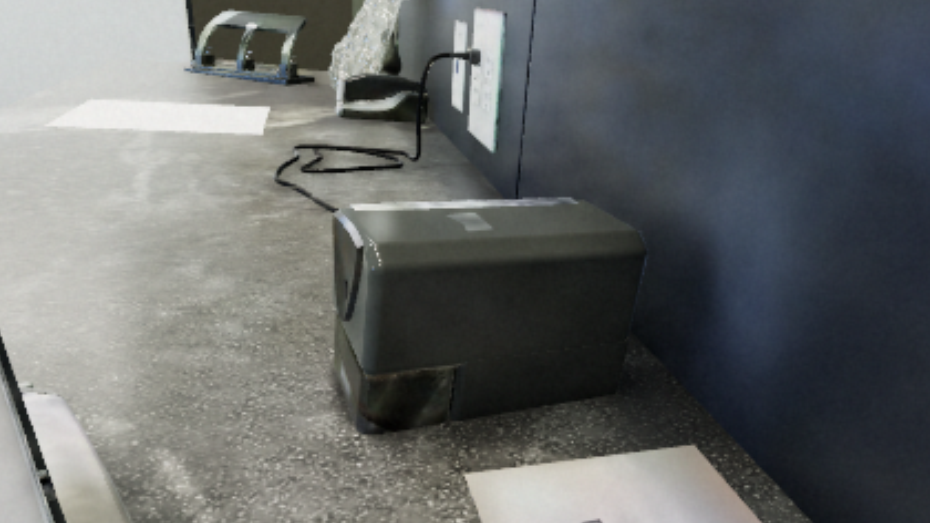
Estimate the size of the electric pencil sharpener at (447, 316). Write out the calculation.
True size ~ 15.7 cm
Edges: (334, 320), (635, 311)
Size in pixels = sqrt((635 - 334)**2 + (320 - 311)**2) = 301 px
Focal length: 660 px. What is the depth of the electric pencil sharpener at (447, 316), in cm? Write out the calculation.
Depth = focal length * true size / size in pixels = 660 * 15.7 / 301 = 34.4 cm
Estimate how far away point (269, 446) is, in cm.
31.3
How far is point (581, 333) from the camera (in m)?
0.35
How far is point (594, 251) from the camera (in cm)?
33.2
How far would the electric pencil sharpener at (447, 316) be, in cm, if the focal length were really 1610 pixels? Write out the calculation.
Depth = focal length * true size / size in pixels = 1610 * 15.7 / 301 = 84.0 cm
